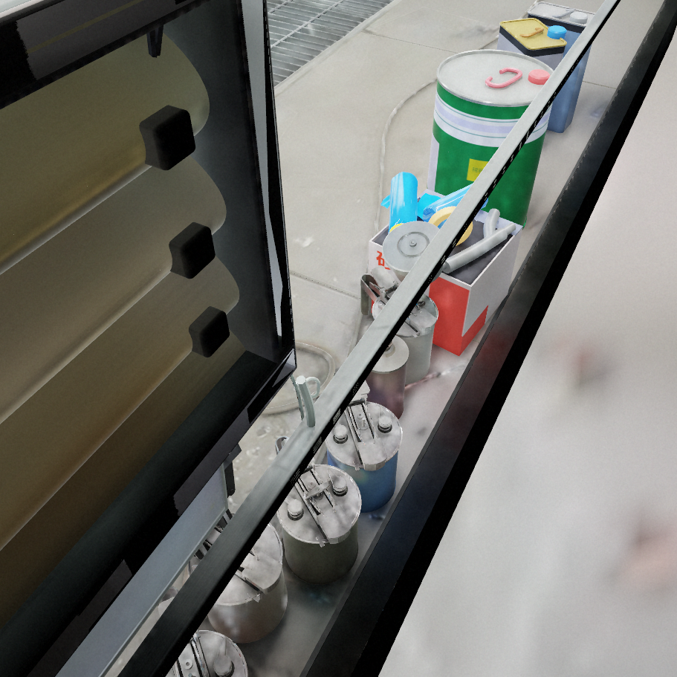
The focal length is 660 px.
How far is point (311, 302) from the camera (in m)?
1.35
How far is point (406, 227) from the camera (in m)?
1.07
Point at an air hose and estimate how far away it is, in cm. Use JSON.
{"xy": [386, 128], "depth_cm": 184.6}
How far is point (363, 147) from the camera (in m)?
1.79
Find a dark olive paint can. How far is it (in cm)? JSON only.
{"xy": [319, 539], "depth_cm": 84.7}
